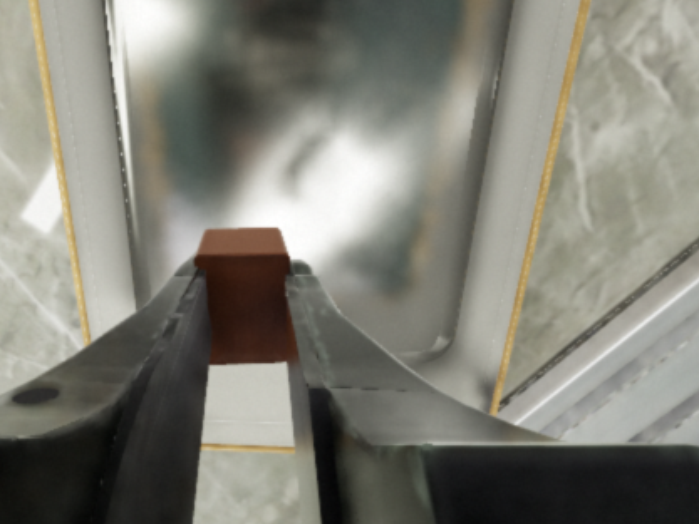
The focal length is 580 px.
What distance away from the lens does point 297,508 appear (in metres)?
0.248

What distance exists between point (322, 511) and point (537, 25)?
0.131 meters

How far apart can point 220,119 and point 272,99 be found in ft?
0.056

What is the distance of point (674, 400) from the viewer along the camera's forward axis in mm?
233

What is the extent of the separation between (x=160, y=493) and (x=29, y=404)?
29mm

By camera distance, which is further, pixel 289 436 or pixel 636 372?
pixel 636 372

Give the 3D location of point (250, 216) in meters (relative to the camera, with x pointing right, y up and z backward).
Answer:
(-0.033, 0.015, -0.187)

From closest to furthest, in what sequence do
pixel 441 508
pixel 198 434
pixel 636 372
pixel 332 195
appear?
pixel 441 508 → pixel 198 434 → pixel 332 195 → pixel 636 372

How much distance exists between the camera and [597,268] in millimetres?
208

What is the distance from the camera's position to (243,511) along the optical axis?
247 millimetres

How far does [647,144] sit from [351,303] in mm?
105

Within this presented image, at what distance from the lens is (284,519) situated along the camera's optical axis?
0.822ft

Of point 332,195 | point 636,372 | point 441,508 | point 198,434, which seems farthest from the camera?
point 636,372

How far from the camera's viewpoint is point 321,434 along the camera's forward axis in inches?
2.87

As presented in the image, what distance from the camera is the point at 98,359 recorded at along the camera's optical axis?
0.081 metres

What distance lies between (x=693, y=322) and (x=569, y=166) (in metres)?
0.085

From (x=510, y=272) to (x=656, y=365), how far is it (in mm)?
102

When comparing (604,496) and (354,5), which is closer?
(604,496)

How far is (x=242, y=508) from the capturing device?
246mm

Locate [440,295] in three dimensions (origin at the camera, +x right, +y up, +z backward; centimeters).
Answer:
(3.1, -1.2, -20.4)

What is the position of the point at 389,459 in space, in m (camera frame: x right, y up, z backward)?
(0.003, -0.014, -0.040)

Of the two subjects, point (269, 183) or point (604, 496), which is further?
point (269, 183)

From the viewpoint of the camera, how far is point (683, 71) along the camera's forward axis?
0.597ft
